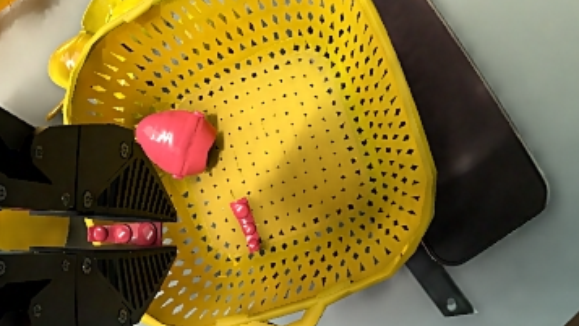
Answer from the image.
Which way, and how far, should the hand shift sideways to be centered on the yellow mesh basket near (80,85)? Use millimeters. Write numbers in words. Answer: left: sixty-one millimetres
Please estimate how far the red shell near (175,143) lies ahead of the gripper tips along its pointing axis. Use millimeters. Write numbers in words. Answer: seventy-four millimetres
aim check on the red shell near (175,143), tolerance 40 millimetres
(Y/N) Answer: N
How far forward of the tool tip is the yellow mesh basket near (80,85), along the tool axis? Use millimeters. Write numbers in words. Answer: thirty-eight millimetres
